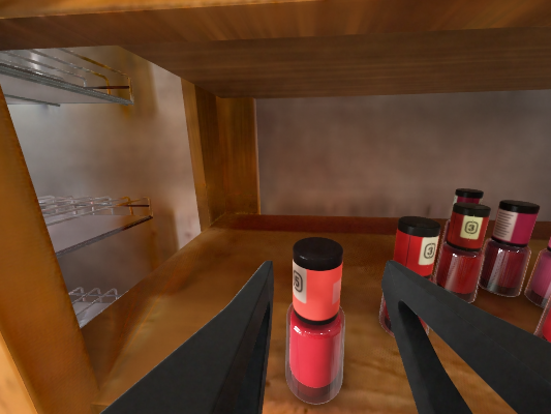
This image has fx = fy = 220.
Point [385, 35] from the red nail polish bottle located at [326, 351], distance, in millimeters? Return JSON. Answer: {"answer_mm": 202}
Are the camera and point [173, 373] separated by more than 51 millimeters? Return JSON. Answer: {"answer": false}
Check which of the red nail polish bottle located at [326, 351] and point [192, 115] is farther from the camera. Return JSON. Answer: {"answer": "point [192, 115]"}
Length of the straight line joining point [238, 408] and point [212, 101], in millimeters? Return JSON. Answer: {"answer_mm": 364}
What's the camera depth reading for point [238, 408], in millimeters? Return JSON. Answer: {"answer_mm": 63}
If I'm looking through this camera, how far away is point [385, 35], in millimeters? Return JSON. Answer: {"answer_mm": 152}
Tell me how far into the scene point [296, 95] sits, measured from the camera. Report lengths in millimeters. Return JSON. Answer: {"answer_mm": 344}
